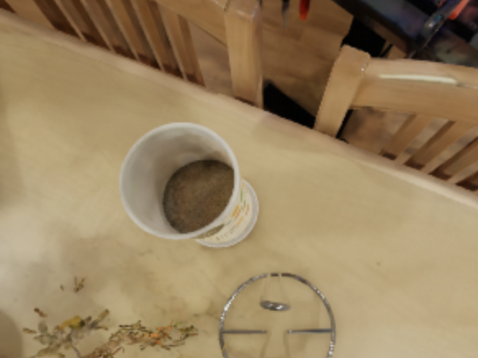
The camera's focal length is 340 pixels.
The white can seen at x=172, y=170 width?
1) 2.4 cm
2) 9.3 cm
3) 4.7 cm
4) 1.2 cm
2

